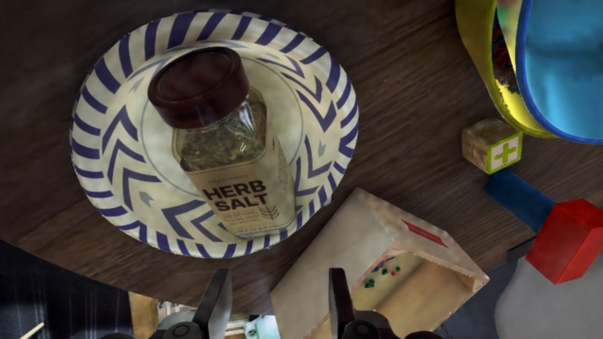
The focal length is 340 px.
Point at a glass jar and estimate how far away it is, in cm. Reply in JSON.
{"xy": [225, 173], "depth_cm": 16.1}
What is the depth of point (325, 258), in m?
0.271
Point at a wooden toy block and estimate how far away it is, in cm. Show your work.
Location: (494, 154)
Edge pixels: (481, 120), (503, 167)
Apparent span = √((503 − 481)² + (167 − 120)²) = 52 px
True span ≈ 4.1 cm
Depth = focal length × true span / apparent span = 340 × 4.1 / 52 = 26.8 cm
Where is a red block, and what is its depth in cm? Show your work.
Location: (564, 260)
Edge pixels: (547, 278), (591, 204)
Apparent span = √((591 − 547)² + (278 − 204)²) = 86 px
True span ≈ 6.7 cm
Depth = focal length × true span / apparent span = 340 × 6.7 / 86 = 26.5 cm
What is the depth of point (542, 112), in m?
0.172
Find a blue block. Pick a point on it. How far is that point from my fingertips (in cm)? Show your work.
Where the fingertips would meet: at (280, 283), depth ≈ 16.1 cm
Blue block: at (524, 197), depth ≈ 28.7 cm
Forward = object depth − fingertip depth = 28.7 − 16.1 = 12.6 cm
Right of the fingertips ≈ 19.9 cm
Down from the fingertips ≈ -3.1 cm
Total distance = √(forward² + right² + down²) = √(12.6² + 19.9² + (-3.1)²) = 23.8 cm
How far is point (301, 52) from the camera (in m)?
0.164
